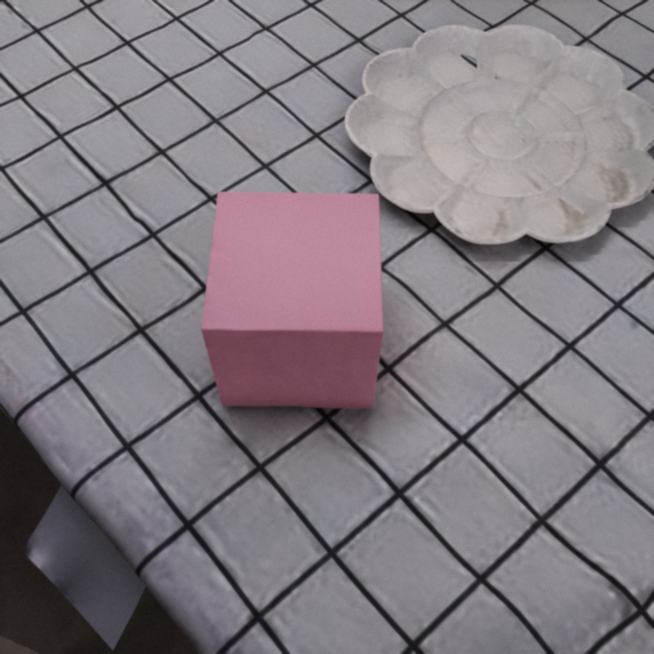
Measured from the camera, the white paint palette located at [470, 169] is 414mm away.
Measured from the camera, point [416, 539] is 305mm away.
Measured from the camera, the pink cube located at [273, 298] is 286mm away.
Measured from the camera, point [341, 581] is 297mm away.
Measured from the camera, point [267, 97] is 446mm away.
